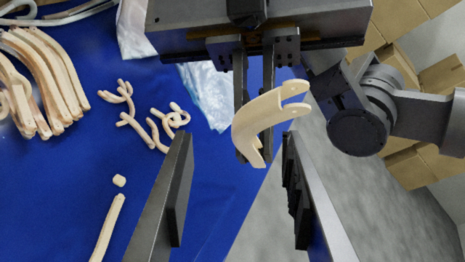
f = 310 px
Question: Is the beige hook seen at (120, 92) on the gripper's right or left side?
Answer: left

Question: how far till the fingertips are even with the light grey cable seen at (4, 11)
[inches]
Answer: 10.4 inches

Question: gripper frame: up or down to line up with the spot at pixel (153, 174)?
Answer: down

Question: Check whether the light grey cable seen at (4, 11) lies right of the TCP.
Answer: no

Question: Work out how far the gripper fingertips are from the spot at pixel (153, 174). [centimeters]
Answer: 31.4 centimeters

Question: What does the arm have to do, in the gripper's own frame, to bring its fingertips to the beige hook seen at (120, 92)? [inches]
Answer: left by 6.3 inches, down by 3.6 inches, forward by 11.4 inches

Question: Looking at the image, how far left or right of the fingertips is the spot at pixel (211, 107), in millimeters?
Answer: left by 40 millimeters

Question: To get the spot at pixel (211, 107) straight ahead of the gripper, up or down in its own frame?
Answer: down

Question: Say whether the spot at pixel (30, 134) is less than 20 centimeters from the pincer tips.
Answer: no

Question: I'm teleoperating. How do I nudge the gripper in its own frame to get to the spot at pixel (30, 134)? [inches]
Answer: left by 8.4 inches, down by 3.3 inches, forward by 6.2 inches

